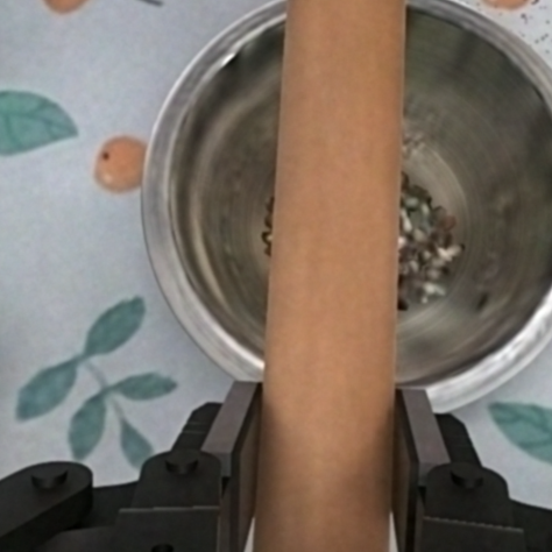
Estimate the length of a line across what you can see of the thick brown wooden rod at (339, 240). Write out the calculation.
Real size ≈ 2.6 cm
Edges: (271, 239), (398, 242)
Size in pixels = √((398 − 271)² + (242 − 239)²) = 127 px
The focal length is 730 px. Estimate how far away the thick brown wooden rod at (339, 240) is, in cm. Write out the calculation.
Distance = focal length × real size ÷ size in pixels = 730 × 2.6 ÷ 127 = 14.9 cm
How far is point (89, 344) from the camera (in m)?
0.264
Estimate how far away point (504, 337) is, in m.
0.206
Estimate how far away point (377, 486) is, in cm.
13.8
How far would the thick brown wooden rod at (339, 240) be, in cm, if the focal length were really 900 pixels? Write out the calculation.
Distance = focal length × real size ÷ size in pixels = 900 × 2.6 ÷ 127 = 18.4 cm
